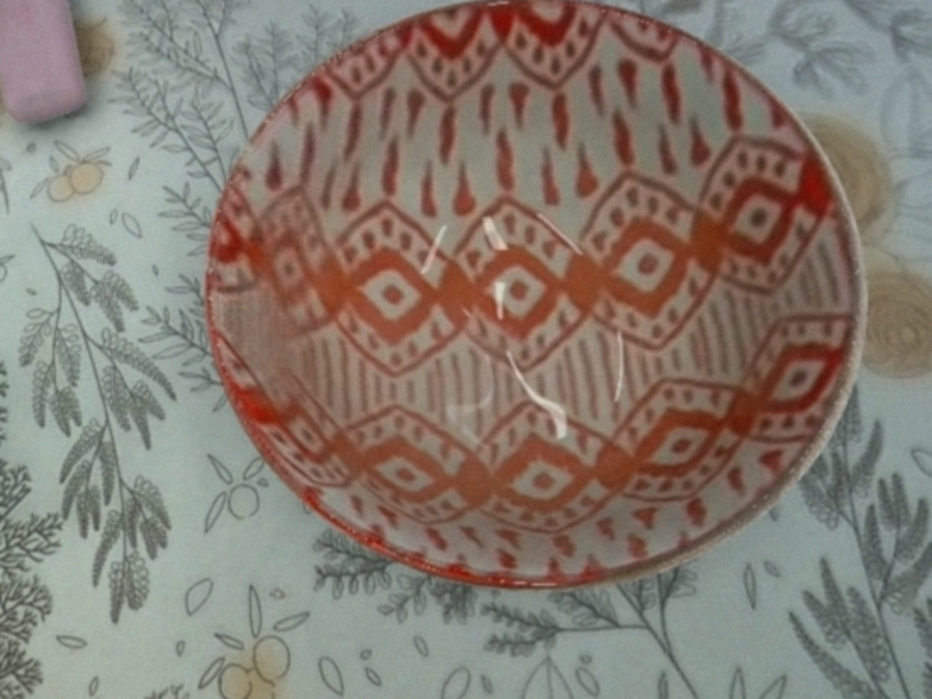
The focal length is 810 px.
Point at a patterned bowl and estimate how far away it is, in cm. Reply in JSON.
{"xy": [515, 184], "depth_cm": 19.6}
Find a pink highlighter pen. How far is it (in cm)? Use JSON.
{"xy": [16, 26], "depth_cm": 23.3}
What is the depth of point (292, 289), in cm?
17.8
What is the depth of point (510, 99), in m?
0.183
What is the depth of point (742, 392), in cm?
15.9
